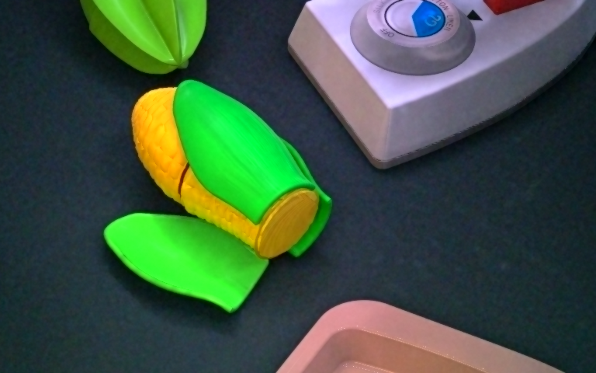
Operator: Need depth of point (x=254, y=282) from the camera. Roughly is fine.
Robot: 49 cm
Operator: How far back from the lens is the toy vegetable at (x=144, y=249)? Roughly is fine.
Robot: 49 cm
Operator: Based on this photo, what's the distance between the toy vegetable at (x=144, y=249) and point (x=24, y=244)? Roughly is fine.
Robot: 4 cm
